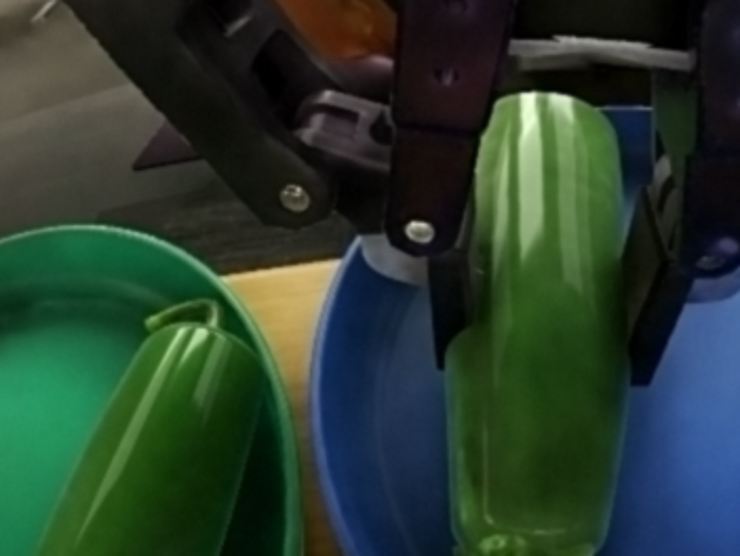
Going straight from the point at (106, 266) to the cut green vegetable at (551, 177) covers 13 cm.
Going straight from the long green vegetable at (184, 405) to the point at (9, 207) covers 186 cm.
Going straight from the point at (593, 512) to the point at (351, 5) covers 179 cm.
